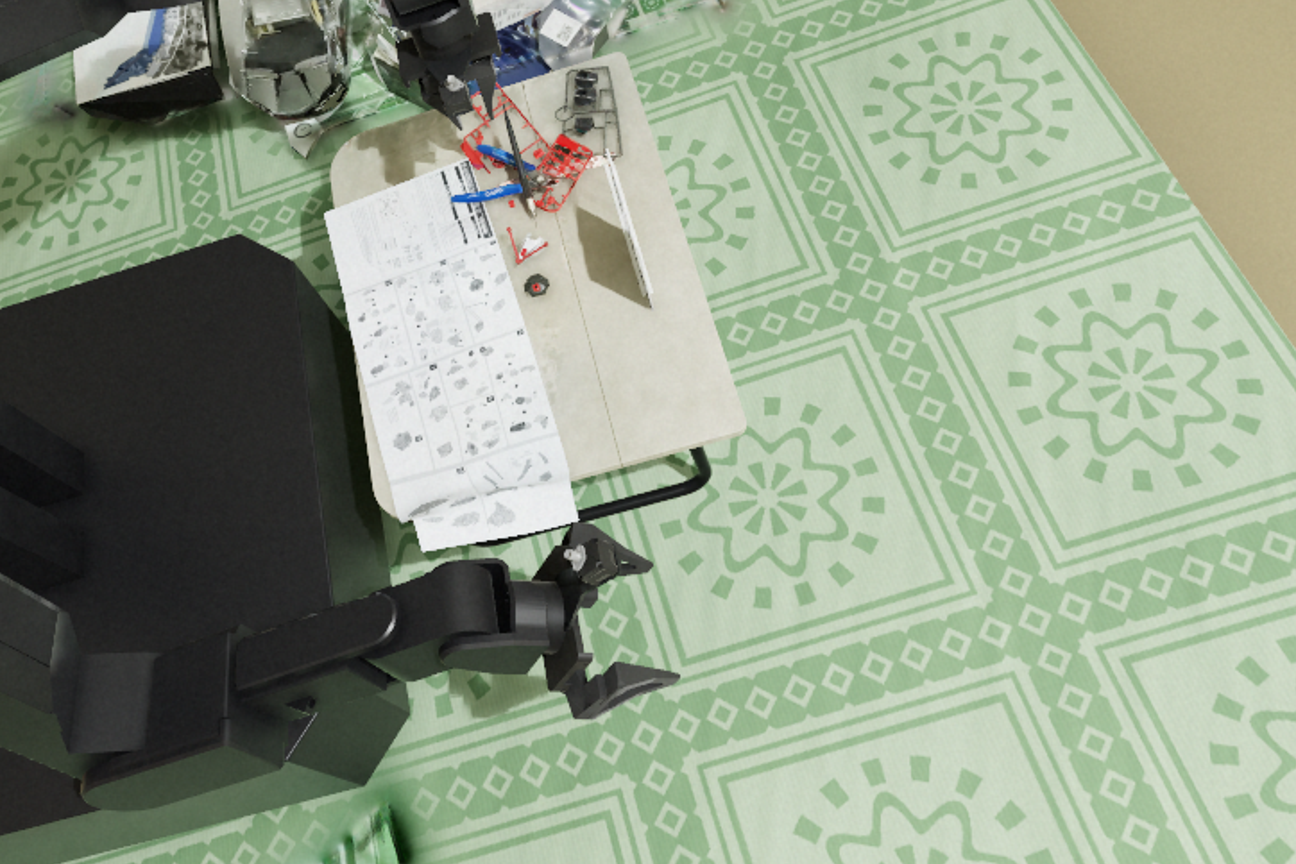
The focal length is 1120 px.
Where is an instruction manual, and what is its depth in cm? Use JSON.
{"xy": [409, 292], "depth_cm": 124.0}
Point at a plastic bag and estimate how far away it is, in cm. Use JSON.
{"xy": [570, 43], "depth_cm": 156.1}
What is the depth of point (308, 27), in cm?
171.1
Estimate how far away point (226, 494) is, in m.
1.167
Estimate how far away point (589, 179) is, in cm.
126.0
